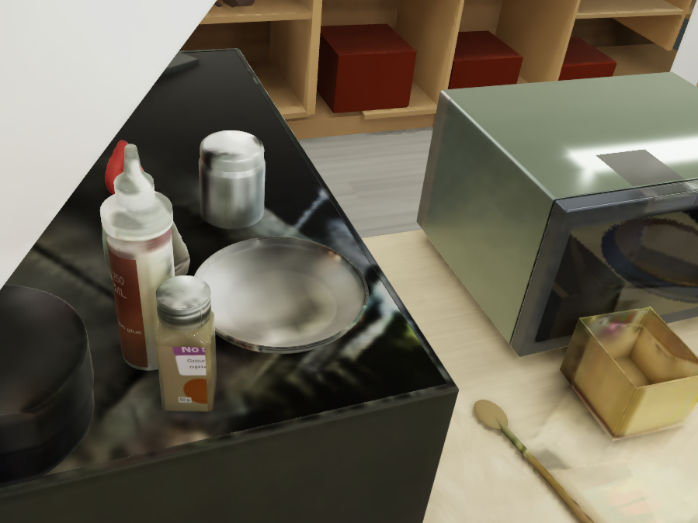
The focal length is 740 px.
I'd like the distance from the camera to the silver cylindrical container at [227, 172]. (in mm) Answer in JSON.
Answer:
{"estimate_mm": 657}
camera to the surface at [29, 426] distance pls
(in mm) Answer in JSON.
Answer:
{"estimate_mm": 434}
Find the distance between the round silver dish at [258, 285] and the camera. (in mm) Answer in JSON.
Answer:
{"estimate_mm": 616}
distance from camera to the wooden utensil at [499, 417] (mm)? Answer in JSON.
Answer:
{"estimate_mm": 1074}
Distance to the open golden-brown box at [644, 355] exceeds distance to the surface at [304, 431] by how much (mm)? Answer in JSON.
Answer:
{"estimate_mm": 652}
